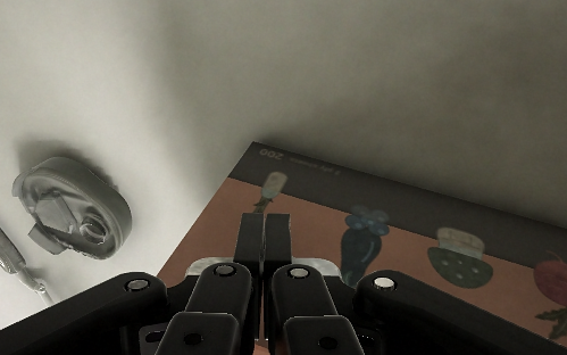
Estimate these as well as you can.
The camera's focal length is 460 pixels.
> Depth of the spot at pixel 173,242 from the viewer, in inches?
It's 13.5 inches away.
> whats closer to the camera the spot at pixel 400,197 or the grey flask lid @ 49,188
The spot at pixel 400,197 is in front.
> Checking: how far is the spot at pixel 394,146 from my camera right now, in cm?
That's 24.0 centimetres.
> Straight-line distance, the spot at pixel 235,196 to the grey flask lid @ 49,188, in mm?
Just about 179 millimetres.
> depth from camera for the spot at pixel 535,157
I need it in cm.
Around 22.0 centimetres.
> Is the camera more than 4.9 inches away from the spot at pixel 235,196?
Yes
